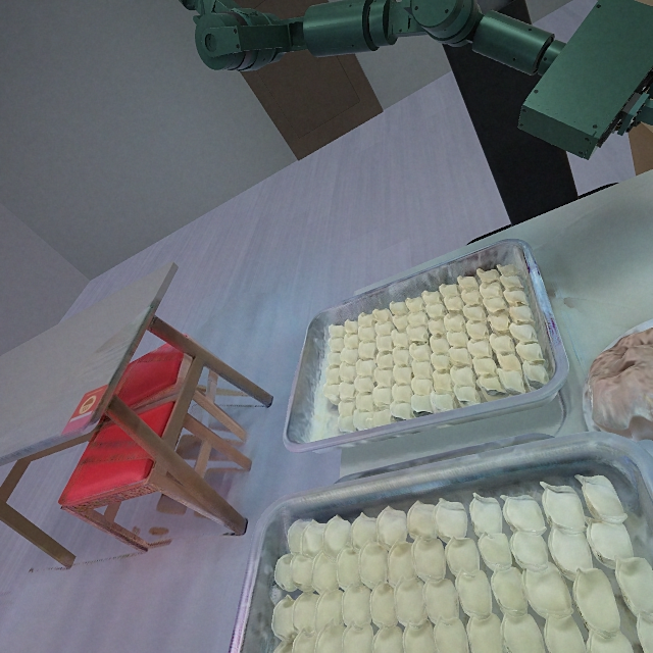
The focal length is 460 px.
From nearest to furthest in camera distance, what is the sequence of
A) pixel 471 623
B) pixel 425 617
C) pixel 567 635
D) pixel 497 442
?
pixel 567 635 → pixel 471 623 → pixel 425 617 → pixel 497 442

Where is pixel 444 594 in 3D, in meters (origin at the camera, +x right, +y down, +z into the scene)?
(0.101, 0.230, 0.395)

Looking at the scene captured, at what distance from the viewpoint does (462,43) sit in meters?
0.563

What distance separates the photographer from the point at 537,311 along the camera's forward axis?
0.604 metres

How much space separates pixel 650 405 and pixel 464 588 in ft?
0.740

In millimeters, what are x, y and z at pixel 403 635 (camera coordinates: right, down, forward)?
(64, 257, 384)

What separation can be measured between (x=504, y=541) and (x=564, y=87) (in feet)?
1.506

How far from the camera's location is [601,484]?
0.391 m

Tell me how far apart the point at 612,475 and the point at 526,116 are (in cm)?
37.9

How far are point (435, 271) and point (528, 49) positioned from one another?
0.318 meters

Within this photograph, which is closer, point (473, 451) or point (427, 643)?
point (427, 643)

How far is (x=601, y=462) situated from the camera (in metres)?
0.394

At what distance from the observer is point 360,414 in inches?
24.92

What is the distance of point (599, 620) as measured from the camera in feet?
1.083

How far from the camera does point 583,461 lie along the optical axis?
1.315 feet

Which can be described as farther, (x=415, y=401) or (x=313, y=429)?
(x=313, y=429)

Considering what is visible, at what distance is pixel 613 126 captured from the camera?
1.557 ft
